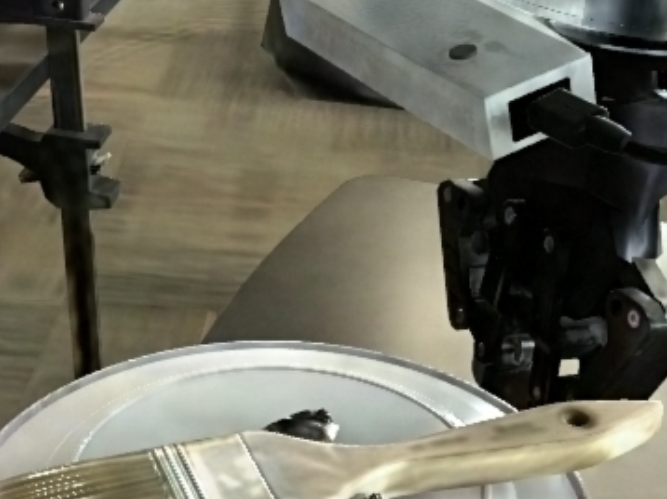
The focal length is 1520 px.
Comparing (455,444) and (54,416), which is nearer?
(455,444)

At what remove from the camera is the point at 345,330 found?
0.71 m

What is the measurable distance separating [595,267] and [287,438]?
141 millimetres

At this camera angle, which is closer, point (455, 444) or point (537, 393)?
point (455, 444)

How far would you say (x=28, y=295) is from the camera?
2.17 metres

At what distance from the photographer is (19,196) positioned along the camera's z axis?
2467mm

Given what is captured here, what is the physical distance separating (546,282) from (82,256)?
1.324 ft

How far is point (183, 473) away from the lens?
424 millimetres

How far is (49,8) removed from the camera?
80.3cm

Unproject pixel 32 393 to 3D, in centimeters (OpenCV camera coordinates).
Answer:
(-38.7, 18.6, 194.0)

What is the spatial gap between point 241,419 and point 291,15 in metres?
0.14

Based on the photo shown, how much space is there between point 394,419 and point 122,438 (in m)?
0.09

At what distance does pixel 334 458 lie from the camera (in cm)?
43.4

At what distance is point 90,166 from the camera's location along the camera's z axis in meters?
0.84

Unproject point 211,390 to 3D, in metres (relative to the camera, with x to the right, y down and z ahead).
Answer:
(-0.039, 0.046, 0.489)

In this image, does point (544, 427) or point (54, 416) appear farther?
point (54, 416)

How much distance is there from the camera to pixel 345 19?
19.14 inches
